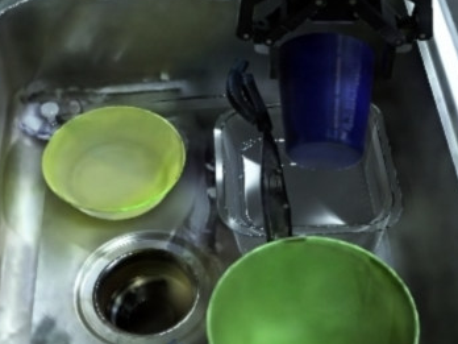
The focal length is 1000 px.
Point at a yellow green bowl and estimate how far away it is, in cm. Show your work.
Position in the image: (111, 183)
Edges: (56, 131), (170, 188)
Span in pixels = √((170 − 56)² + (188 − 131)²) = 127 px
Real span ≈ 12.0 cm
Depth = focal length × real span ÷ span in pixels = 1000 × 12.0 ÷ 127 = 94.5 cm
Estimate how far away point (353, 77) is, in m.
0.810
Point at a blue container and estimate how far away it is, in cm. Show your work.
Position in the image: (321, 81)
Edges: (326, 32), (326, 169)
Span in pixels = 169 − 32 = 137 px
Real span ≈ 11.3 cm
Depth = focal length × real span ÷ span in pixels = 1000 × 11.3 ÷ 137 = 82.5 cm
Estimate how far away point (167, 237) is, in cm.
86.8
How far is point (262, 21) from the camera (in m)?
0.811
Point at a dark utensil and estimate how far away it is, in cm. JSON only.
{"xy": [259, 116], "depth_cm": 85.4}
